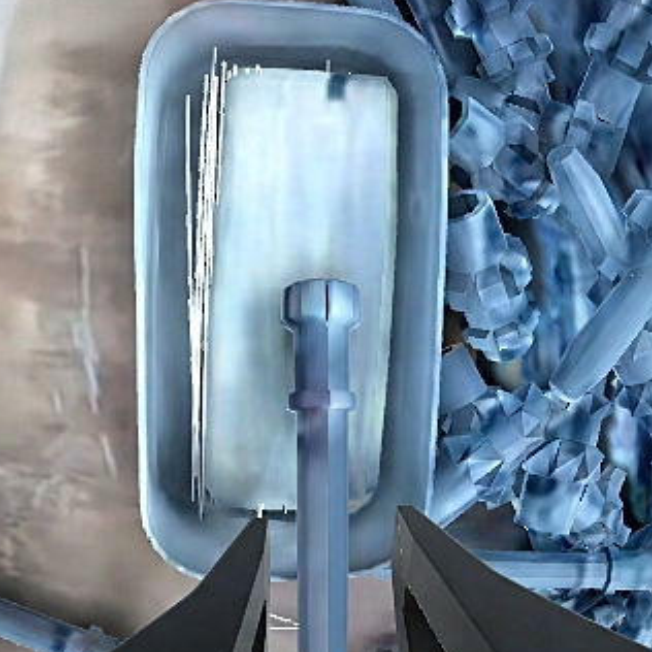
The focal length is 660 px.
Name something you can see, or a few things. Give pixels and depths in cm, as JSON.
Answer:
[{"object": "blue-grey stem", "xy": [322, 446], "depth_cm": 13.3}]

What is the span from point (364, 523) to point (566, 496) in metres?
0.050

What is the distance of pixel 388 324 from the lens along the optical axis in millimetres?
156

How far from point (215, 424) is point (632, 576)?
12.1cm

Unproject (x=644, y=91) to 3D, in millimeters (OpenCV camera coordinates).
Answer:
(96, -67, 173)

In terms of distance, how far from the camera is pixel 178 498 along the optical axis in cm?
16.3

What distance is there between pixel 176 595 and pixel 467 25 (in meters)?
0.167

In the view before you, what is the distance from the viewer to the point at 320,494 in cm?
13.1

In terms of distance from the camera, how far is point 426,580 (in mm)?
86

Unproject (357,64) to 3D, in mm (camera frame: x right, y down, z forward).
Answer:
(8, -65, 156)

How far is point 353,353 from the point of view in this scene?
155mm

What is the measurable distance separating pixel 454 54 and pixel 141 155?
87mm

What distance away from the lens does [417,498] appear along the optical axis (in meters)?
0.142

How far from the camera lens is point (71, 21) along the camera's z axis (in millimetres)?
148

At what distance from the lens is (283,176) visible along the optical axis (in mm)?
146
